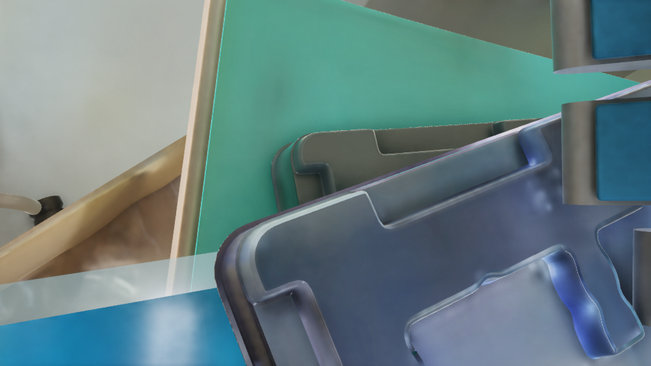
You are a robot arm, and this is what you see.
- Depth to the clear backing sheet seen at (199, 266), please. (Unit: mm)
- 195 mm
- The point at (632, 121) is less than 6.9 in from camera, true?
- yes
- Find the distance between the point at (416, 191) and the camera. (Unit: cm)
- 14.8 cm
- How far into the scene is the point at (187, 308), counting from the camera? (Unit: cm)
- 19.0 cm
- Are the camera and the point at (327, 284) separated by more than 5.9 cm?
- yes
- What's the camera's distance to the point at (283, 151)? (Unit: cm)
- 21.9 cm
